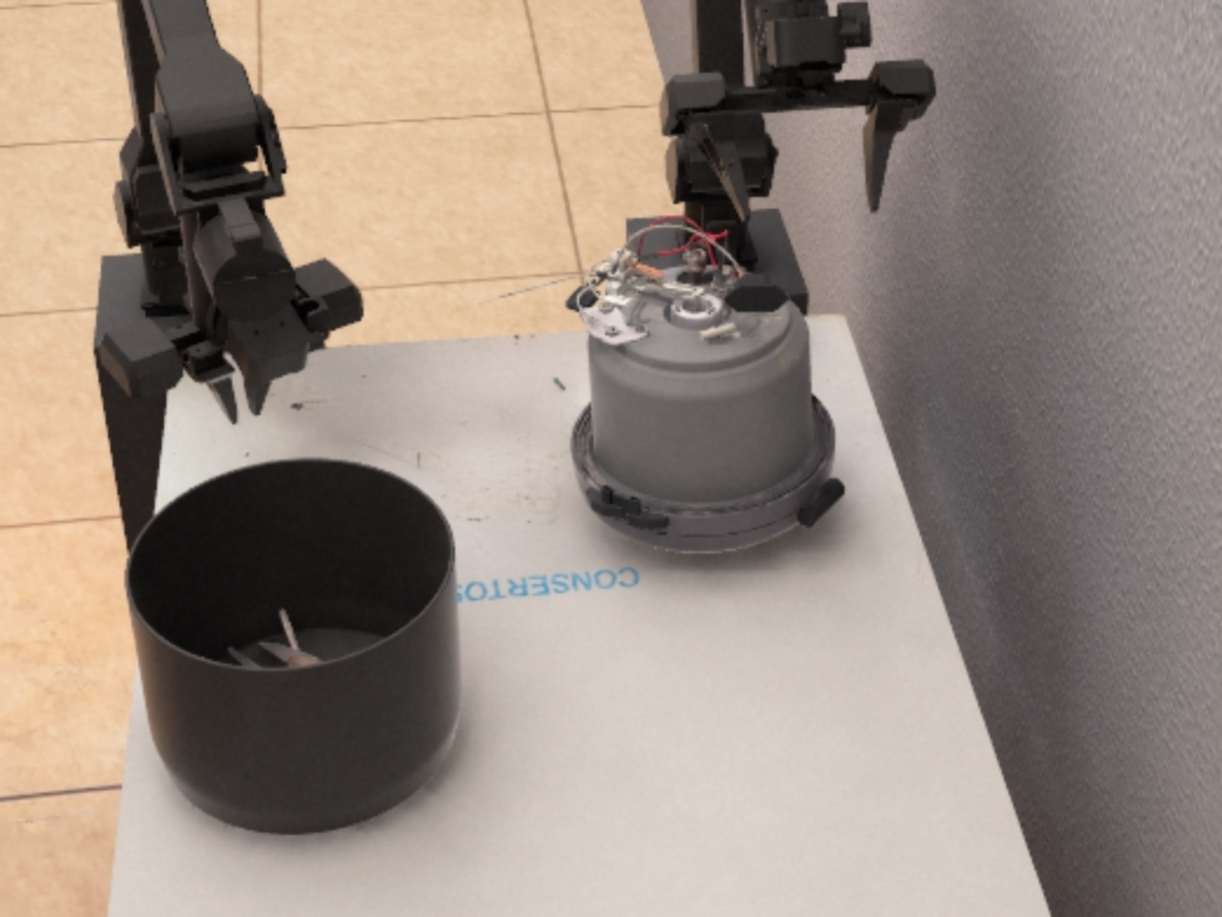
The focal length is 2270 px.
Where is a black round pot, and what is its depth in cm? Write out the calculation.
Location: (338, 519)
Edges: (272, 459), (333, 829)
Size in the image = sqrt((333 - 272)**2 + (829 - 459)**2) = 375 px
Physical size ~ 24.8 cm
Depth = focal length * physical size / size in the image = 2270 * 24.8 / 375 = 150.1 cm
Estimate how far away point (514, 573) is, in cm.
164.8
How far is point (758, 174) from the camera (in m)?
1.910
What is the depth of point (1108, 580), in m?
1.540
